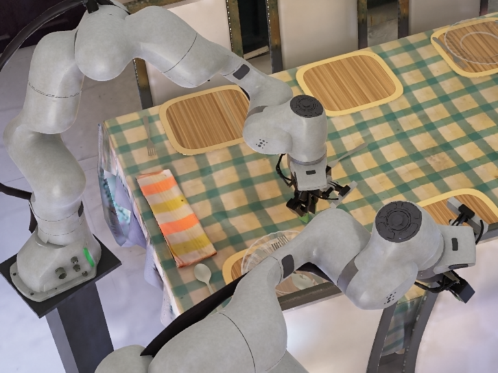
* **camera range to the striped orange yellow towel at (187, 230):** 7.3 feet
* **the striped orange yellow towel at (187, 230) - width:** 0.3 feet
